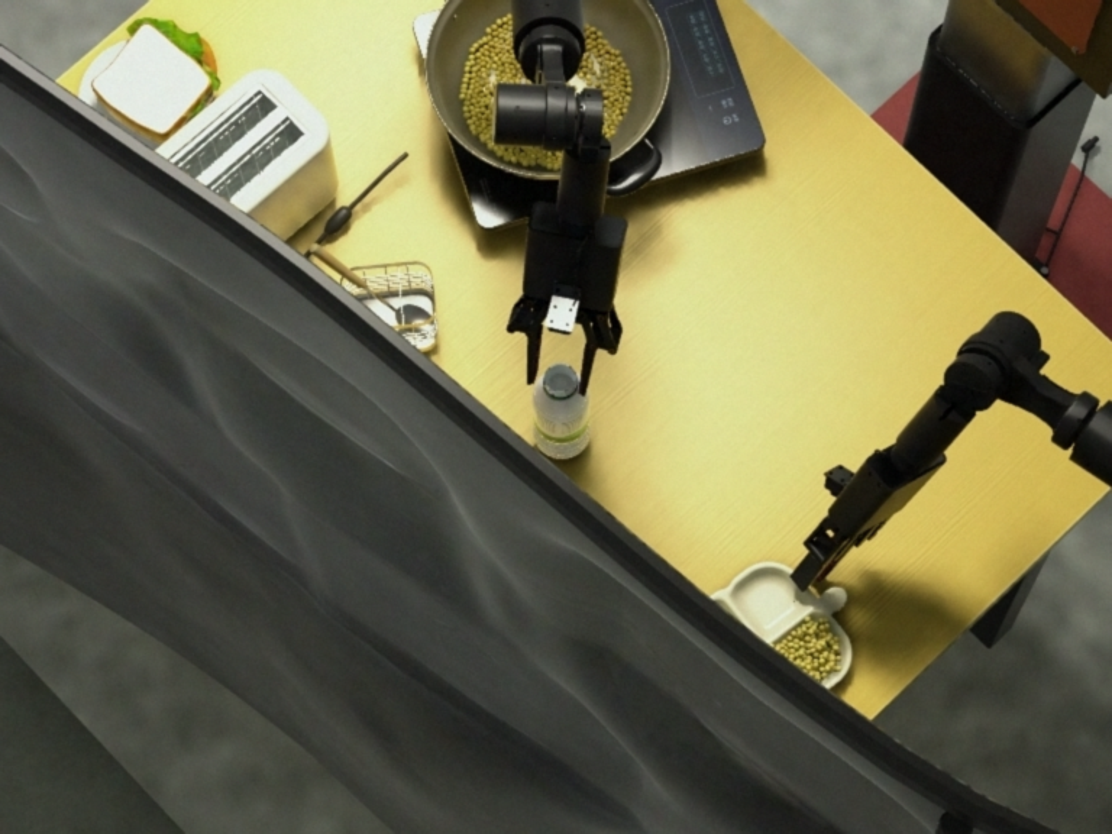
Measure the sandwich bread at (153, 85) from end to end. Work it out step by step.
True size ~ 10.9 cm
Endpoints: (118, 55), (189, 117)
Size in the image = sqrt((189 - 118)**2 + (117 - 55)**2) = 94 px
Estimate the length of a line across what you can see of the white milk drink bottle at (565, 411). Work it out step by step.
True size ~ 6.0 cm
Endpoints: (532, 411), (589, 411)
Size in the image = 589 - 532 = 57 px
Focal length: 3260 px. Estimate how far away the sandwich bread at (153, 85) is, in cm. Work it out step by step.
Depth = focal length * true size / size in the image = 3260 * 10.9 / 94 = 378.0 cm
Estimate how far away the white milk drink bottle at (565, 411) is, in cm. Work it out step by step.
Depth = focal length * true size / size in the image = 3260 * 6.0 / 57 = 343.2 cm
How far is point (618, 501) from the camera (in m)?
3.536
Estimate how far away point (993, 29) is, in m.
3.509
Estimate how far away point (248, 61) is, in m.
3.701
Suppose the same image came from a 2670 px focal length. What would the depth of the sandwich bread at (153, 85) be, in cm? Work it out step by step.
Depth = focal length * true size / size in the image = 2670 * 10.9 / 94 = 309.6 cm
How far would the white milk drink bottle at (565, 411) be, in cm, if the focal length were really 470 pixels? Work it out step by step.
Depth = focal length * true size / size in the image = 470 * 6.0 / 57 = 49.5 cm
